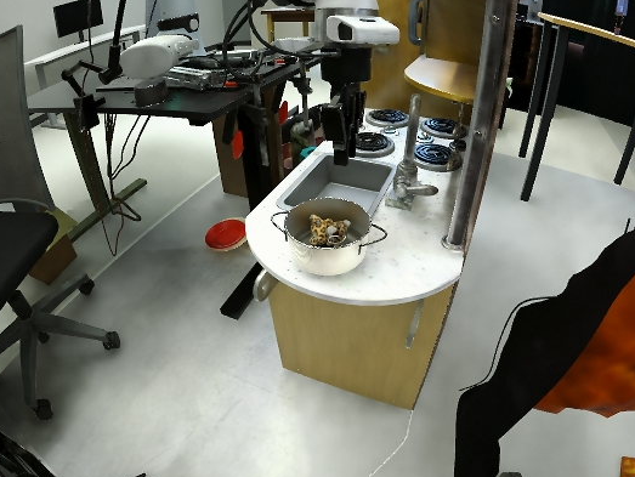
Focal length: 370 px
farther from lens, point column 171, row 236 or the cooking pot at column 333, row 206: point column 171, row 236
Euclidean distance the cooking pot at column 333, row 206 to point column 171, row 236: 118 cm
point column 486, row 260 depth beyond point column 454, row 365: 36 cm
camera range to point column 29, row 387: 84 cm
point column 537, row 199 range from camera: 172 cm
